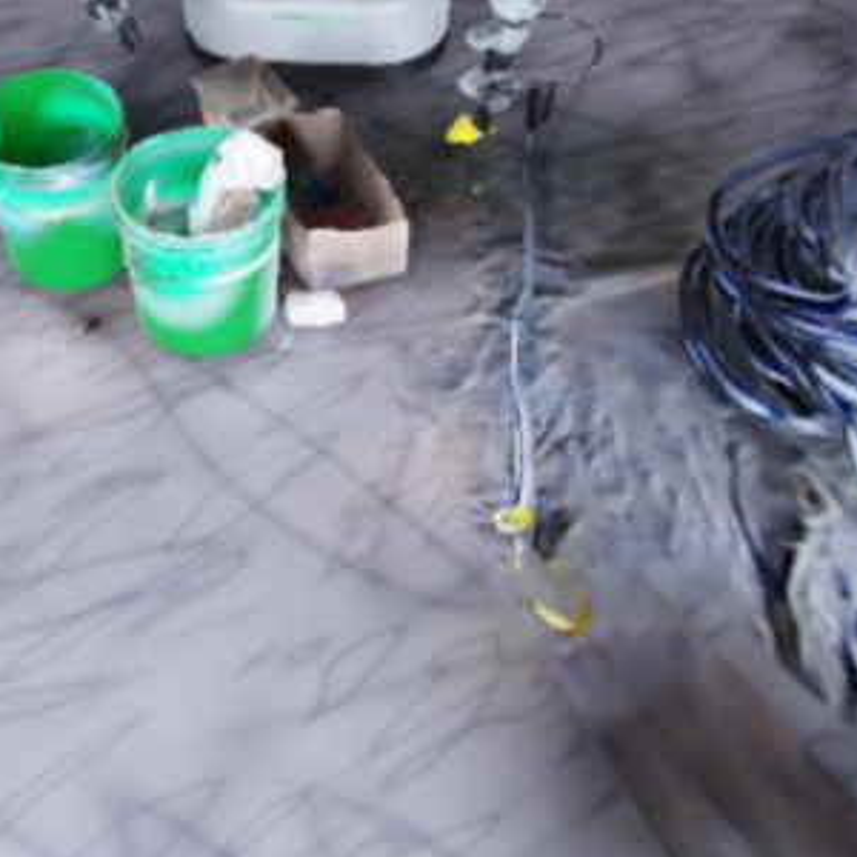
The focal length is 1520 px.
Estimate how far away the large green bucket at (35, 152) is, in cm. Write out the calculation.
True size ≈ 41.6 cm
Edges: (47, 71), (47, 287)
Size in the image = 287 - 71 = 216 px
Distance = focal length × true size / size in the image = 1520 × 41.6 / 216 = 292.7 cm
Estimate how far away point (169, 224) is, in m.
2.91
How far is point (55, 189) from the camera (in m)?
2.73
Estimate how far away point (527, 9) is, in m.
2.71
